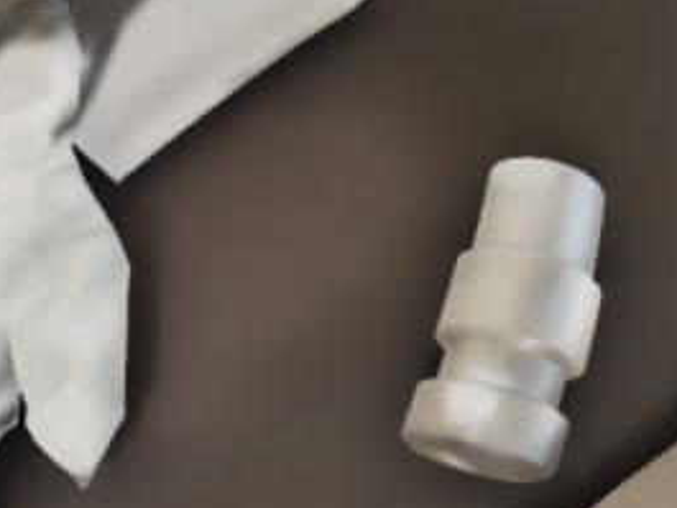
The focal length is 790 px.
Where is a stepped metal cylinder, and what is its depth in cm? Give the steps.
Position in the image: (512, 317)
Edges: (471, 472), (571, 166)
Apparent span = √((571 − 471)² + (472 − 166)²) = 322 px
Physical span ≈ 3.5 cm
Depth = focal length × physical span / apparent span = 790 × 3.5 / 322 = 8.6 cm
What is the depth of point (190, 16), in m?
0.111
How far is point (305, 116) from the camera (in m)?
0.110
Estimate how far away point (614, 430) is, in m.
0.090
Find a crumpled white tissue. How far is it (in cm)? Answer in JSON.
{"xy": [16, 243], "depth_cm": 9.4}
